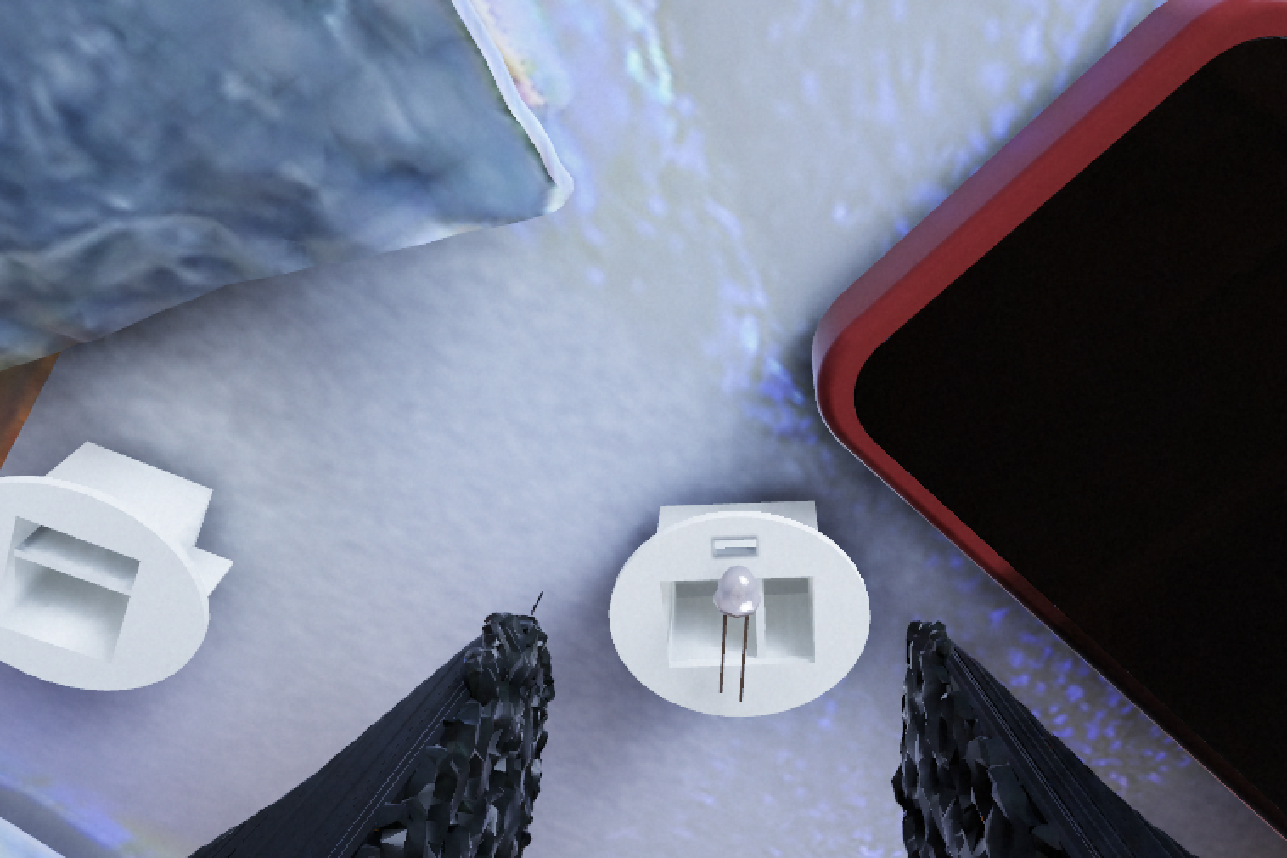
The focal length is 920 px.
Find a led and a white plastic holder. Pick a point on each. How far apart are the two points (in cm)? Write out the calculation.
Led: at (739, 597), depth ≈ 10.5 cm
White plastic holder: at (133, 592), depth ≈ 11.1 cm
Difference across the image ≈ 7.4 cm
Depth difference = 11.1 - 10.5 = 0.6 cm
Distance = sqrt(difference across the image^2 + depth difference^2) = sqrt(7.4^2 + 0.6^2) = 7.4 cm
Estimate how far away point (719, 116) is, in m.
0.102
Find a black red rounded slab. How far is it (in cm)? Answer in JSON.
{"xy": [1262, 225], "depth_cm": 9.1}
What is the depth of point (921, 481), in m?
0.106
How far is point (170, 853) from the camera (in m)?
0.159
